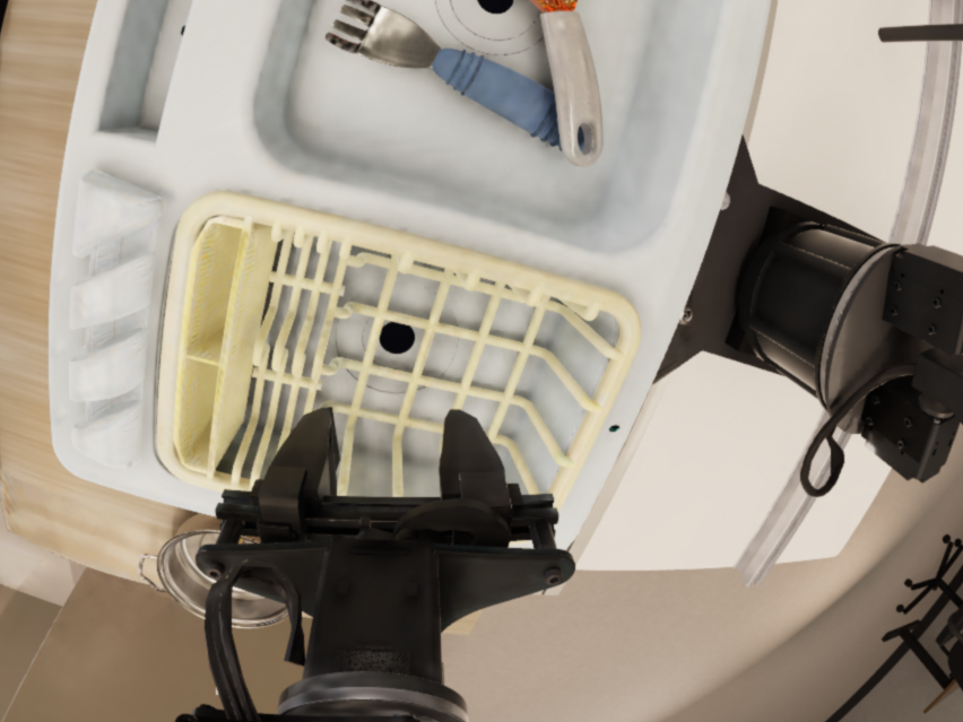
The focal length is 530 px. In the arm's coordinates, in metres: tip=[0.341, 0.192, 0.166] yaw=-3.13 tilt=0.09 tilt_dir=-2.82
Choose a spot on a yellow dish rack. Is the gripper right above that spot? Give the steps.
Yellow dish rack: at (215, 372)
Spot straight below the gripper: (383, 351)
Offset right in the picture ≈ -0.079 m
Offset up in the picture ≈ 0.003 m
Picture right, in the arm's axes = (cos(yaw), sin(yaw)) = (cos(-3.13), sin(-3.13)) = (-1.000, -0.012)
Picture up, in the arm's axes = (-sin(yaw), cos(yaw)) = (0.012, -1.000)
Move = offset right · picture right + offset up · picture up = -0.079 · (-1.000, -0.012) + 0.003 · (0.012, -1.000) = (0.079, -0.002) m
Goal = tip + move = (0.341, 0.192) + (0.079, -0.002) = (0.420, 0.190) m
Length of the move = √(0.079² + (-0.002)²) = 0.079 m
Lined up (within 0.02 m)? 0.079 ≥ 0.02, so no
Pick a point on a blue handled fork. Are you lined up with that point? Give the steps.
Blue handled fork: at (493, 79)
Spot straight below the gripper: (383, 351)
Offset right in the picture ≈ 0.050 m
Offset up in the picture ≈ 0.130 m
Picture right, in the arm's axes = (cos(yaw), sin(yaw)) = (cos(-3.13), sin(-3.13)) = (-1.000, -0.012)
Picture up, in the arm's axes = (-sin(yaw), cos(yaw)) = (0.012, -1.000)
Move = offset right · picture right + offset up · picture up = 0.050 · (-1.000, -0.012) + 0.130 · (0.012, -1.000) = (-0.048, -0.131) m
Goal = tip + move = (0.341, 0.192) + (-0.048, -0.131) = (0.293, 0.061) m
Length of the move = √((-0.048)² + (-0.131)²) = 0.140 m
Lined up (within 0.02 m)? 0.140 ≥ 0.02, so no
